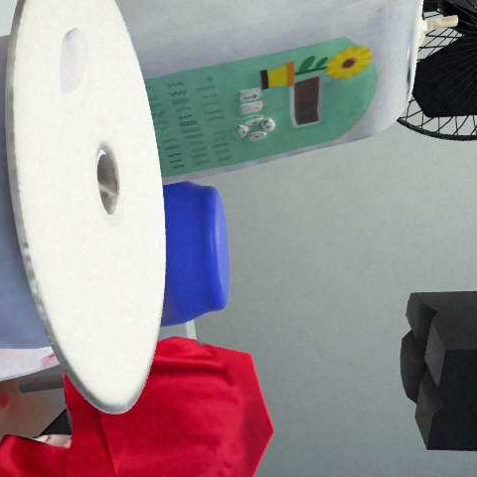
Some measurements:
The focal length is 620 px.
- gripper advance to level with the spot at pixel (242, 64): 249mm
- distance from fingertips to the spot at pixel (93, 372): 46mm
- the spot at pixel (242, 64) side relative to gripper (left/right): Right
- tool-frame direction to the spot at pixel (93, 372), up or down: Down
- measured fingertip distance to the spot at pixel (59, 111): 64mm
